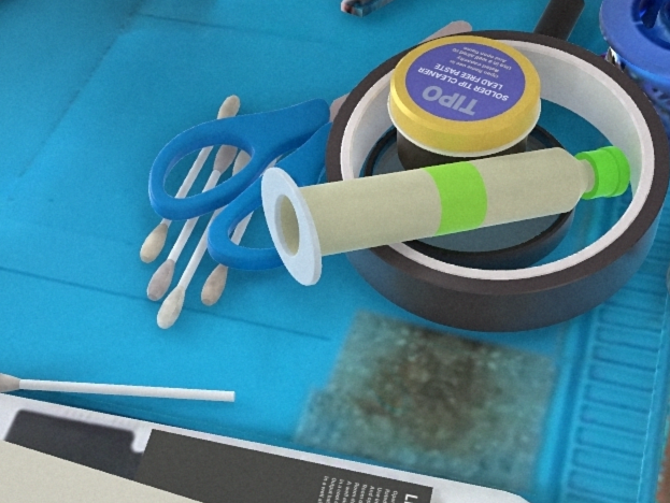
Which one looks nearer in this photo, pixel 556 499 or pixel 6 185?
pixel 556 499

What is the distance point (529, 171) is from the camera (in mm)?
301

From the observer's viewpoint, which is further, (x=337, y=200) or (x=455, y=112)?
(x=455, y=112)

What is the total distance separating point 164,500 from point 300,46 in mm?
293

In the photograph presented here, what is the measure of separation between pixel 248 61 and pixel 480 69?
0.097m

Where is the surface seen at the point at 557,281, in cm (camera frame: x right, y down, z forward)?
(5.6, 0.7, 28.8)

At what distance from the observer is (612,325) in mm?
305

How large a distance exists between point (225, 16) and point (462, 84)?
119 mm

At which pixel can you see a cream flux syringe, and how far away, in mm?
(551, 190), 302 mm

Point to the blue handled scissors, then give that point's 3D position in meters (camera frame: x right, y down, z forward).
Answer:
(308,131), at (-0.008, -0.036, 0.344)

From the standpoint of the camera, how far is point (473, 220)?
0.296m

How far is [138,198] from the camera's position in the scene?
13.52 inches

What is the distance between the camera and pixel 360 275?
0.317 m

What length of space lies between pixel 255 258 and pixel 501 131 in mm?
75

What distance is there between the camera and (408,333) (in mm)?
306

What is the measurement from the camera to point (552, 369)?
297 mm

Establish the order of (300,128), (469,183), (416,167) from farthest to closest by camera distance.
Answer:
1. (300,128)
2. (416,167)
3. (469,183)

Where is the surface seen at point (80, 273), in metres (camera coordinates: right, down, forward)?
(-0.074, 0.006, 0.325)

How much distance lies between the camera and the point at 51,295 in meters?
0.320

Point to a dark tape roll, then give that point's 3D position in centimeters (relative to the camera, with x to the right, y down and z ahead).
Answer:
(354,130), at (0.5, -3.4, 32.1)
